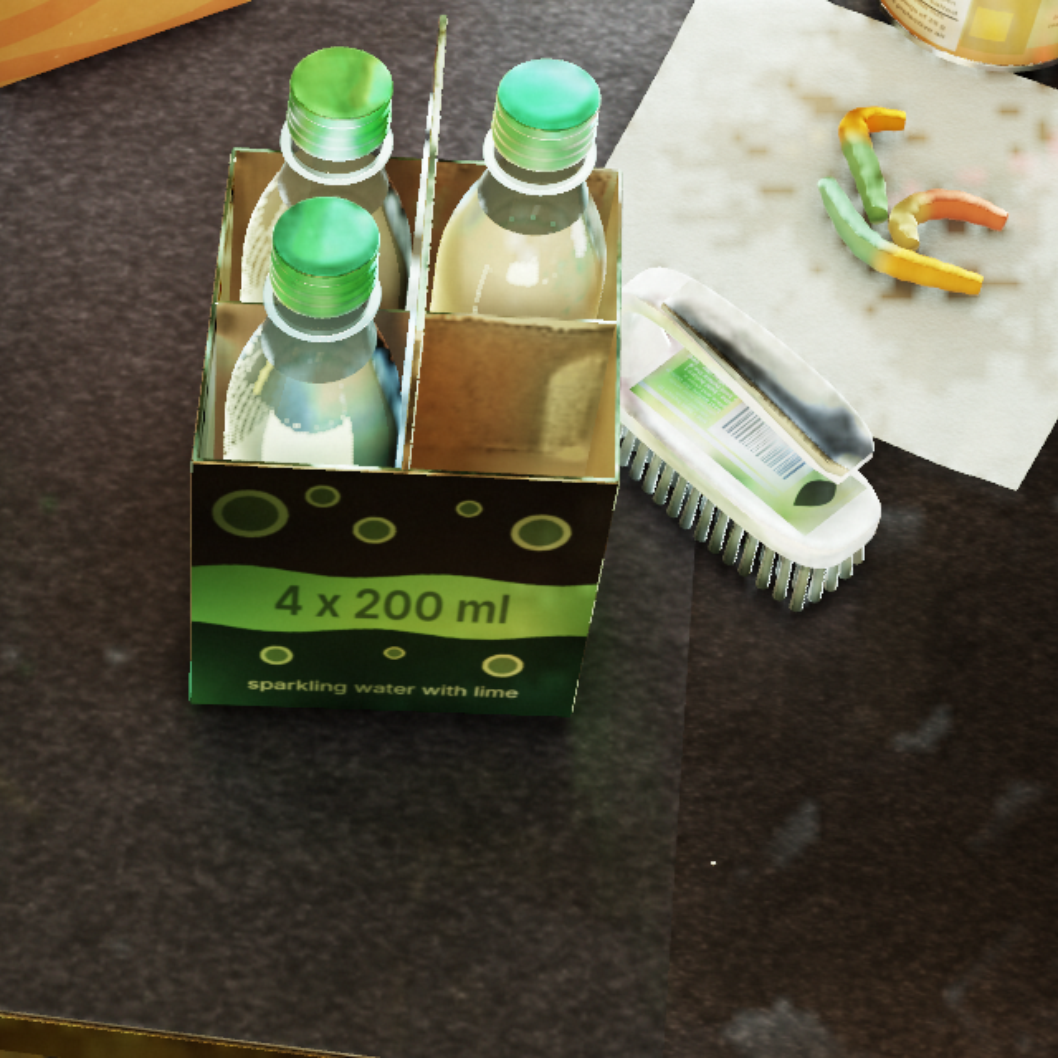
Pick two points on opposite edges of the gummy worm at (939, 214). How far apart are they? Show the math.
True size ≈ 3.6 cm
Opposite edges: (887, 227), (991, 203)
Size in pixels = √((991 − 887)² + (227 − 203)²) = 107 px
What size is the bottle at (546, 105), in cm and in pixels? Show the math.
True size ≈ 3.0 cm
Opposite edges: (536, 171), (554, 59)
Size in pixels = √((554 − 536)² + (171 − 59)²) = 113 px
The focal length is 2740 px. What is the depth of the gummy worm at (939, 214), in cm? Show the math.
Distance from the camera = focal length × true size / size in pixels = 2740 × 3.6 / 107 = 92.2 cm
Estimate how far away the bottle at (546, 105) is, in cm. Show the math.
Distance from the camera = focal length × true size / size in pixels = 2740 × 3.0 / 113 = 72.7 cm
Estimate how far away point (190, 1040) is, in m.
0.730
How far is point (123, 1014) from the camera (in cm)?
73.1
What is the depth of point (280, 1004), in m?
0.735
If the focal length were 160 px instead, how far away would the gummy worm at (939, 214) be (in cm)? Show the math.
Distance from the camera = focal length × true size / size in pixels = 160 × 3.6 / 107 = 5.4 cm
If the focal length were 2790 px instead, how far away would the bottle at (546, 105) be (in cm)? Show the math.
Distance from the camera = focal length × true size / size in pixels = 2790 × 3.0 / 113 = 74.1 cm
